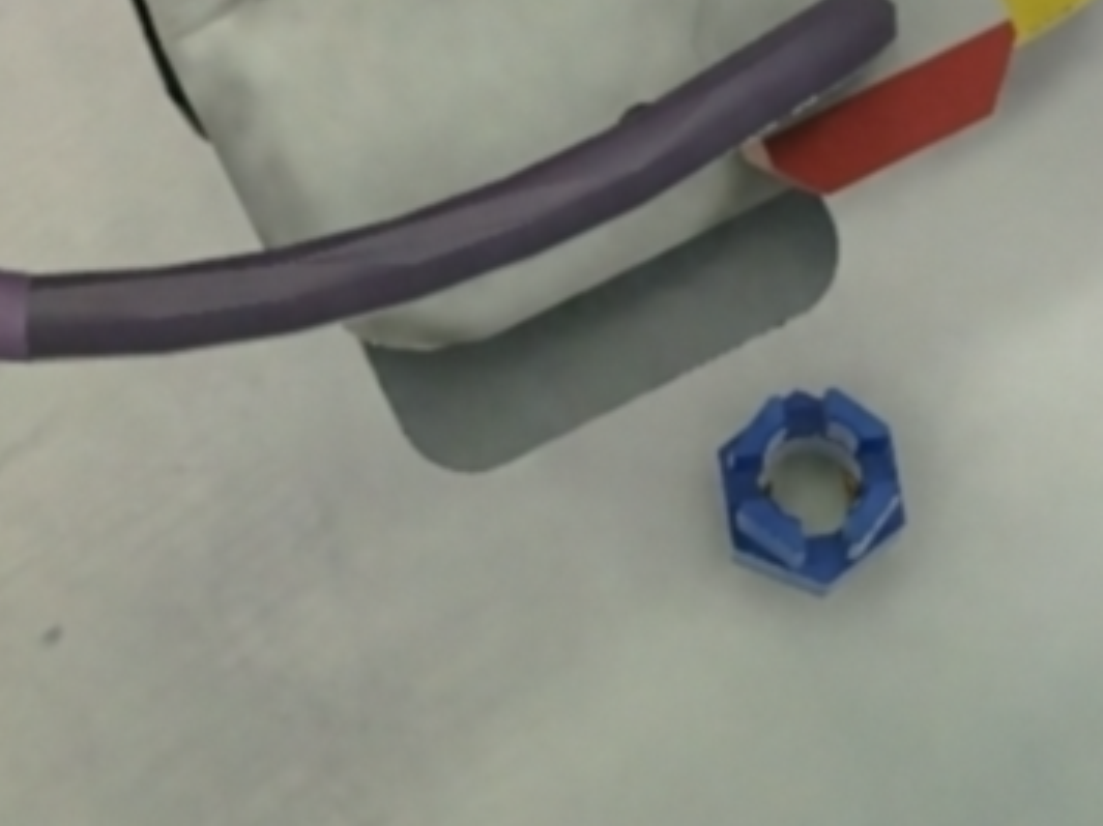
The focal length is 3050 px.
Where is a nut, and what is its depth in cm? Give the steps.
Position in the image: (781, 554)
Endpoints: (792, 391), (827, 595)
Span in pixels = √((827 - 792)² + (595 - 391)²) = 207 px
Real span ≈ 3.4 cm
Distance = focal length × real span / span in pixels = 3050 × 3.4 / 207 = 50.1 cm
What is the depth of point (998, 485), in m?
0.516
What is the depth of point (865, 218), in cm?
53.2
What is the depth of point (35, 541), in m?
0.507
